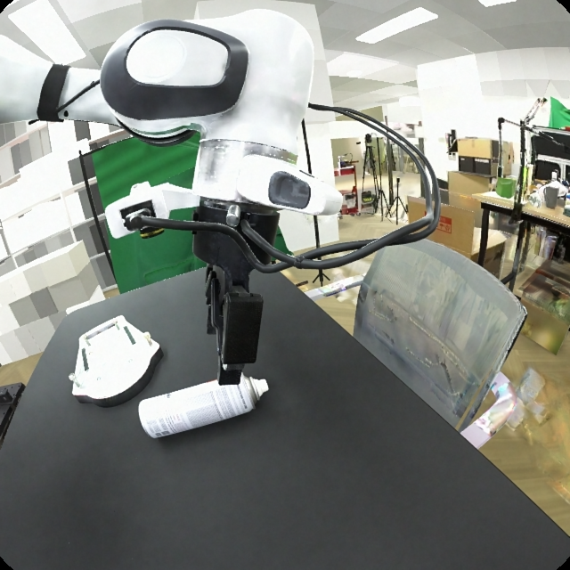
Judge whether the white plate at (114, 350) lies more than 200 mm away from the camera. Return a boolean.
True
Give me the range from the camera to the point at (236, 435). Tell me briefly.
292 mm, roughly.
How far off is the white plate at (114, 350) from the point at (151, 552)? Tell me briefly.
~378 mm
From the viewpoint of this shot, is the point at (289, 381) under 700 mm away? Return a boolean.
True
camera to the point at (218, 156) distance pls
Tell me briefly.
Roughly 183 mm from the viewpoint.
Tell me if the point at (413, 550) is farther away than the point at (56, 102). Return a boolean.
False
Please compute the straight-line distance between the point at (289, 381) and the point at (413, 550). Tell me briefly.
~271 mm
